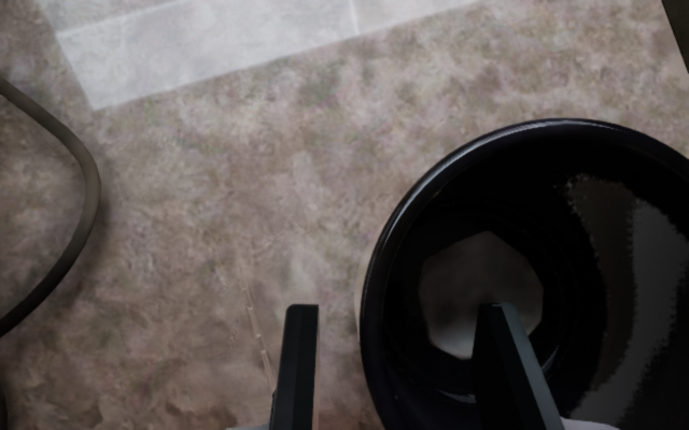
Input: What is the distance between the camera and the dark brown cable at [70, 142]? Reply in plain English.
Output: Its depth is about 201 mm.
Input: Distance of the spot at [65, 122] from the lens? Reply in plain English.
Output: It's about 217 mm away.
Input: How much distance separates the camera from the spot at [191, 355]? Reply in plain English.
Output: The spot at [191, 355] sits about 210 mm away.
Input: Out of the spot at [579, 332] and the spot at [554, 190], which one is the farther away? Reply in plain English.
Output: The spot at [579, 332] lies farther out.
